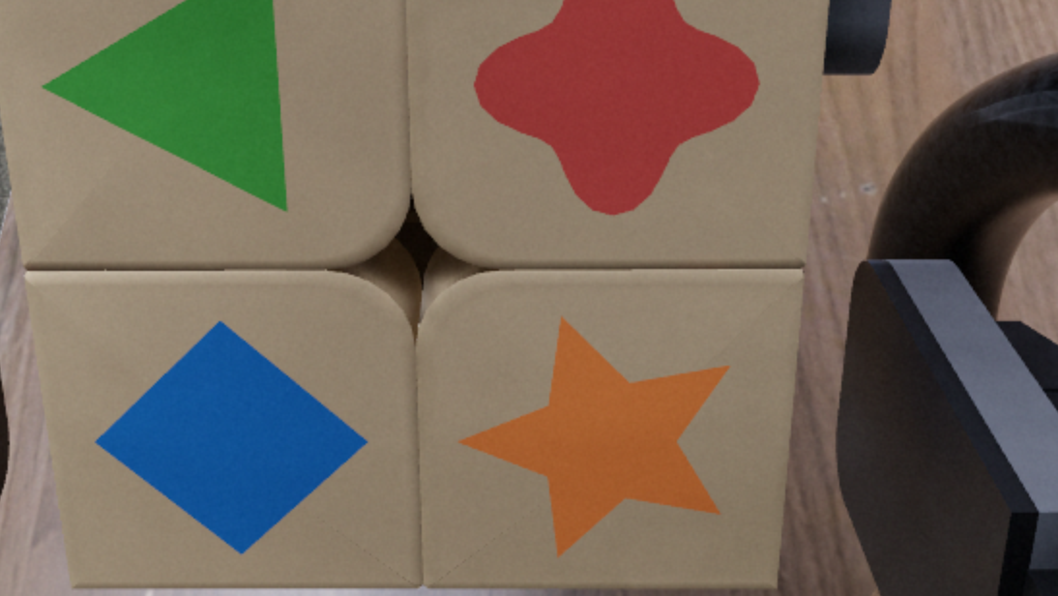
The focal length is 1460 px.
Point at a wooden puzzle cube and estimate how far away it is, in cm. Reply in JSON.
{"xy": [546, 167], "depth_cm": 8.8}
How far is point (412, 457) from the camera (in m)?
0.097
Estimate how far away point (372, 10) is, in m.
0.084
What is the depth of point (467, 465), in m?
0.097
